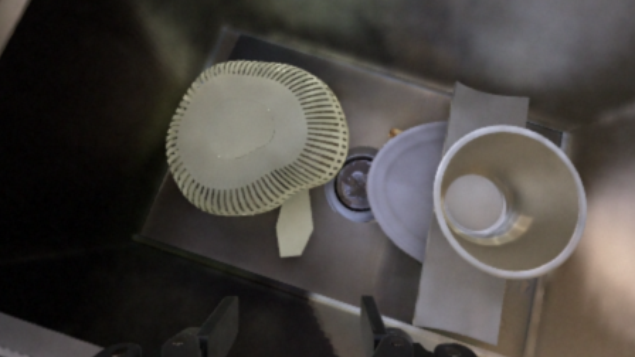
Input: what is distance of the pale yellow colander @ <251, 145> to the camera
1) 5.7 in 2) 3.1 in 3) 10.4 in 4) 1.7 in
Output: 3
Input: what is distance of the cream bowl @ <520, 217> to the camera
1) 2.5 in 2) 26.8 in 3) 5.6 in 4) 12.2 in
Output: 4
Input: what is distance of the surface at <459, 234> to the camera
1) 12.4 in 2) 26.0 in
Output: 1
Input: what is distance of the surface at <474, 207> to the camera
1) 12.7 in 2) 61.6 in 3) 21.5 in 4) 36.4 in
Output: 1
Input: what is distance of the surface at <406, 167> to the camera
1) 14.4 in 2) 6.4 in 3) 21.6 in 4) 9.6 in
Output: 1
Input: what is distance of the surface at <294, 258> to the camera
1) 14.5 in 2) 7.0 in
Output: 1
